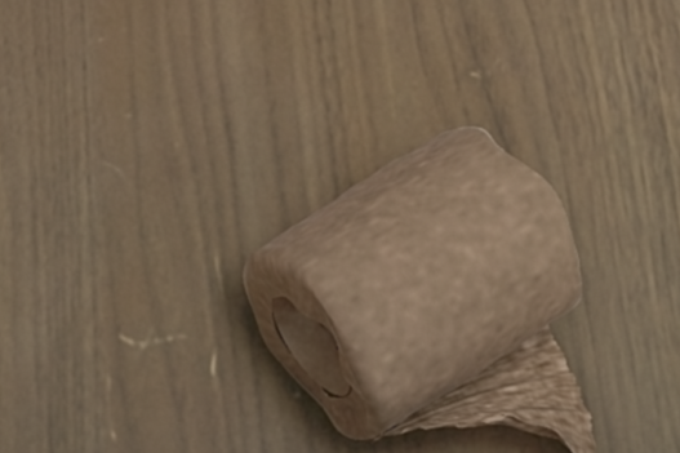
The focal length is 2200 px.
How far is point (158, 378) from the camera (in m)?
0.633
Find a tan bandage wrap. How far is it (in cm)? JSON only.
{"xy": [417, 272], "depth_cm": 59.1}
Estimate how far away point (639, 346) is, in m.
0.655
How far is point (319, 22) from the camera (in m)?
0.711
